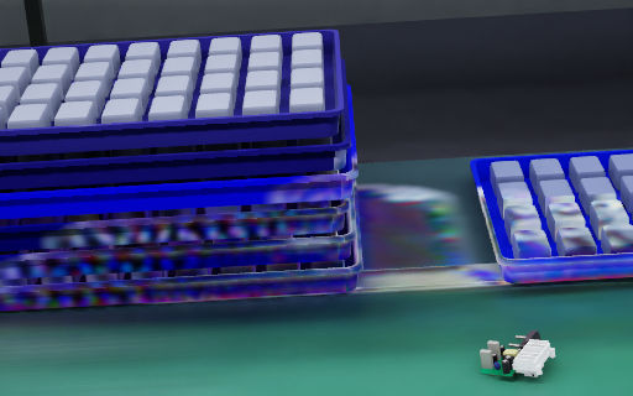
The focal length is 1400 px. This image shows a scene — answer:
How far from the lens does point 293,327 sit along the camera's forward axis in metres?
1.608

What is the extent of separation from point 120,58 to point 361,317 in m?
0.524

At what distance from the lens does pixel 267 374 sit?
1.516 meters

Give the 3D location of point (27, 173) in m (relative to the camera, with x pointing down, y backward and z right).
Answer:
(-0.028, -1.604, -0.330)

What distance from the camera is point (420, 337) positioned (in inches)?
61.80

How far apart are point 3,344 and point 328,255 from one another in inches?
15.32

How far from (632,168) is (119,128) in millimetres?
704

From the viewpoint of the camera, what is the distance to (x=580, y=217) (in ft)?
5.680

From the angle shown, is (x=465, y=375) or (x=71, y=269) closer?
(x=465, y=375)

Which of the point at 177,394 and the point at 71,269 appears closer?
the point at 177,394

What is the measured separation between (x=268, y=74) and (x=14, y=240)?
0.360 metres

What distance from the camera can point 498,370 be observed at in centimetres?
148.5

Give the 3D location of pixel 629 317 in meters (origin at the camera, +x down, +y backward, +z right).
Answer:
(0.134, -1.582, 0.353)

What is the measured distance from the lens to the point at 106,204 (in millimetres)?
1626

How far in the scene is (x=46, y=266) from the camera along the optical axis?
1.656 metres

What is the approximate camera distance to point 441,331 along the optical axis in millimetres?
1580

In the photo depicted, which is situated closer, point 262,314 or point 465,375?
point 465,375

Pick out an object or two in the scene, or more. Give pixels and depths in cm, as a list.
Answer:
- blue tray [594, 209]: 175.5 cm
- electronic assembly [529, 353]: 146.5 cm
